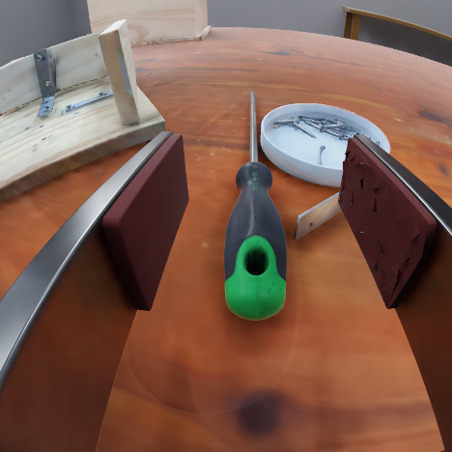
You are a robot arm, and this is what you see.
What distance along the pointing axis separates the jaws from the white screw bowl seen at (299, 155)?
around 10.5 centimeters
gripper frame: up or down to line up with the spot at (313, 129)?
down
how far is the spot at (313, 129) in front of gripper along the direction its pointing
around 14.2 centimeters
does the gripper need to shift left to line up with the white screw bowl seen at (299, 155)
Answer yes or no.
no
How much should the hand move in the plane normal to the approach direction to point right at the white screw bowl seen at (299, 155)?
right: 3.0 centimeters and down: 3.5 centimeters
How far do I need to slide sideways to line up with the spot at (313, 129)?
right: 4.7 centimeters
